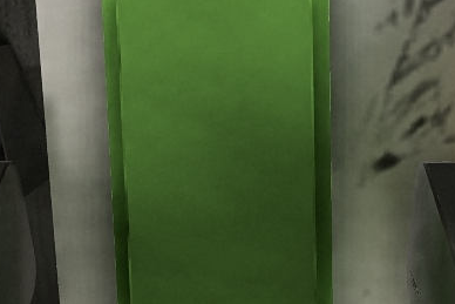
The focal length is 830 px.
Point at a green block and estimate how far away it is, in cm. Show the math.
Position in the image: (182, 121)
Endpoints: (111, 183), (331, 177)
Size in pixels = √((331 - 111)² + (183 - 177)²) = 220 px
Actual size ≈ 3.2 cm
Distance from the camera = focal length · actual size / size in pixels = 830 · 3.2 / 220 = 12.1 cm
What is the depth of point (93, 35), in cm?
13.5
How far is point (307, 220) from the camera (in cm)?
11.7
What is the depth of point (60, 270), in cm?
14.1
